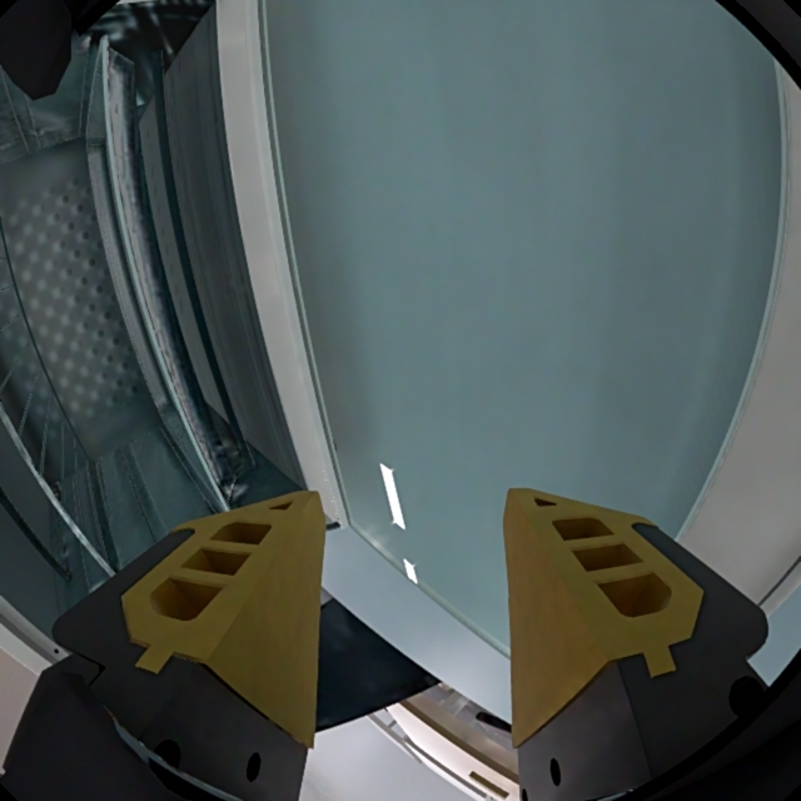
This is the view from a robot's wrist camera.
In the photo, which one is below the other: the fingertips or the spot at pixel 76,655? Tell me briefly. In the photo, the spot at pixel 76,655 is below the fingertips.
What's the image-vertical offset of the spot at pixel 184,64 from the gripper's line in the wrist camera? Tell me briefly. 0.177 meters up.
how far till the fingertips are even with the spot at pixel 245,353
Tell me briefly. Approx. 0.140 meters.
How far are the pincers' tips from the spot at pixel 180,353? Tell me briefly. The fingertips are 0.163 meters from the spot at pixel 180,353.
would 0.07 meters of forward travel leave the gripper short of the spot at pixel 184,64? Yes.
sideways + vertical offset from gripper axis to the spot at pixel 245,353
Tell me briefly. Move 0.106 meters left and 0.018 meters down.
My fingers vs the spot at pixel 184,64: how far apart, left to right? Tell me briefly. Should be 0.139 meters left.
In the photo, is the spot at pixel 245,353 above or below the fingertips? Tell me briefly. The spot at pixel 245,353 appears above the fingertips in the photo.
